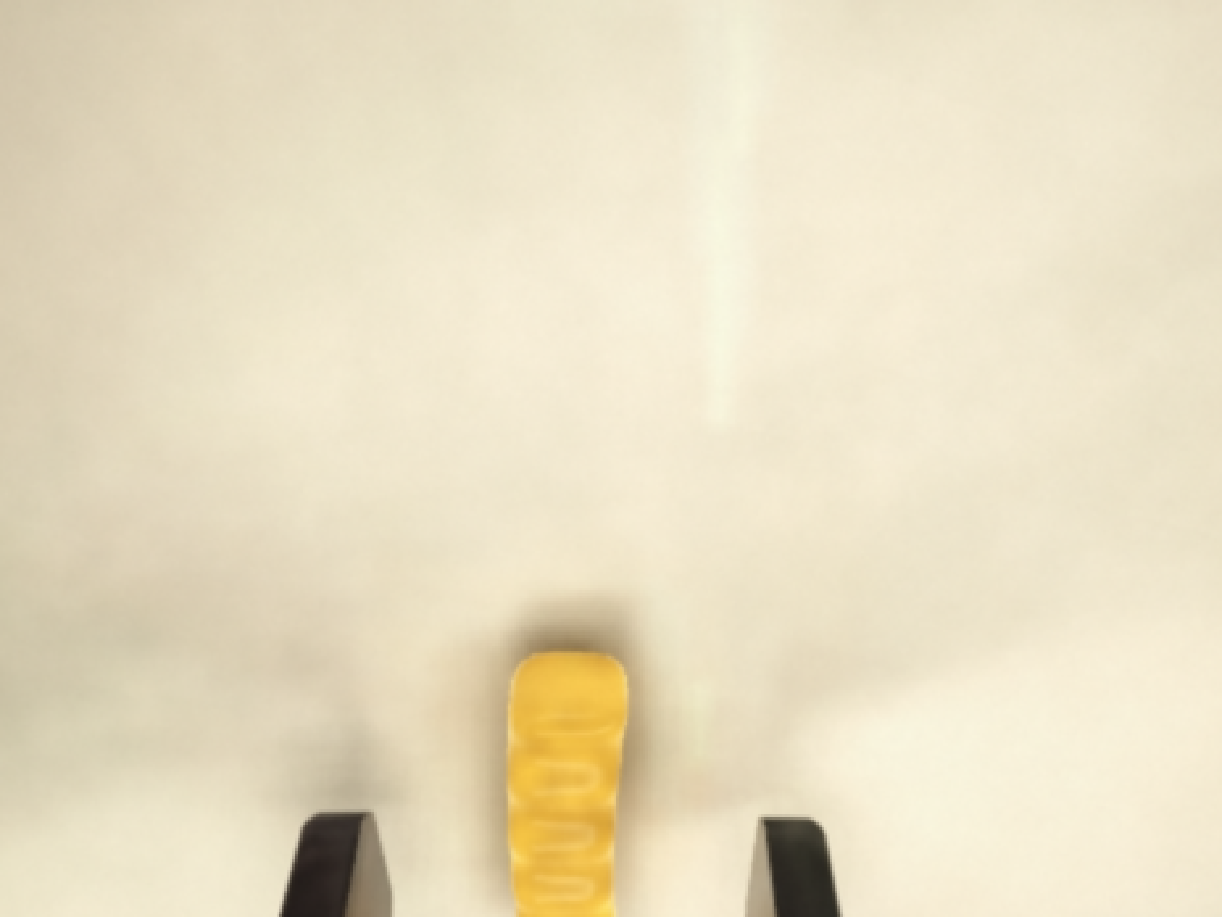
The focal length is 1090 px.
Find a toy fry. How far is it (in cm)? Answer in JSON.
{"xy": [554, 739], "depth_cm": 10.9}
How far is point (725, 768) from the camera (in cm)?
13.0
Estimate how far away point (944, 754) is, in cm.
12.9
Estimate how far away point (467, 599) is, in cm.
11.3
